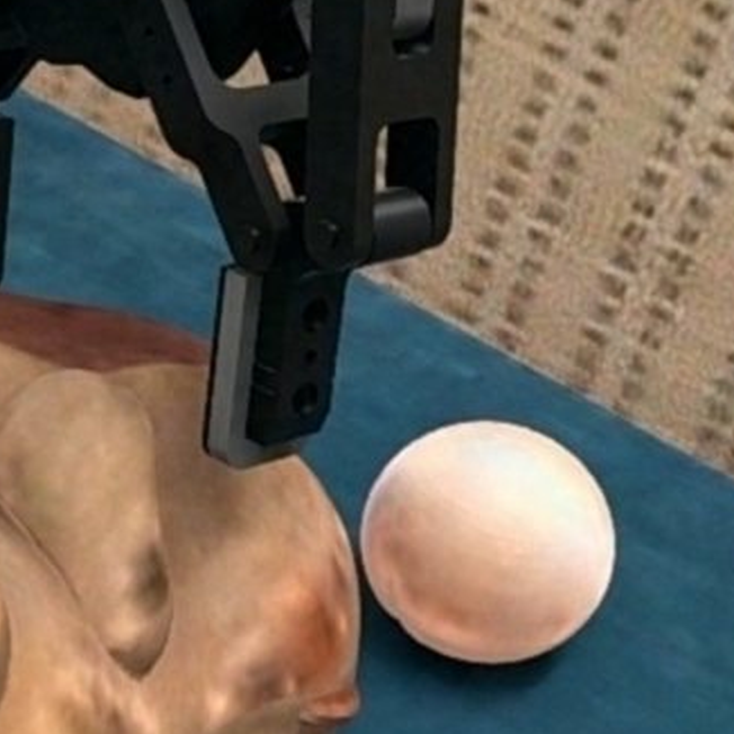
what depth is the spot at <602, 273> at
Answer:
roughly 113.8 cm
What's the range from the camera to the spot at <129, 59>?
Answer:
roughly 48.8 cm
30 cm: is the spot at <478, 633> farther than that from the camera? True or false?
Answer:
true
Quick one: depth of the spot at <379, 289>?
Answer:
roughly 83.5 cm
